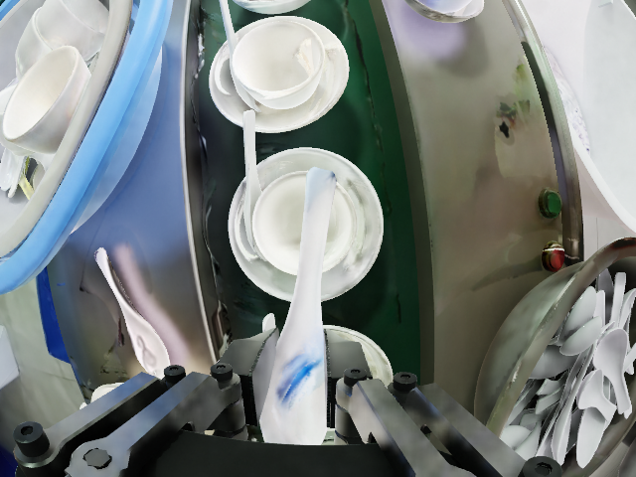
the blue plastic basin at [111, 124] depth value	116 mm.
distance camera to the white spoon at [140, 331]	218 mm.
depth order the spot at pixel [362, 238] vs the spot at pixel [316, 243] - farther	The spot at pixel [362, 238].
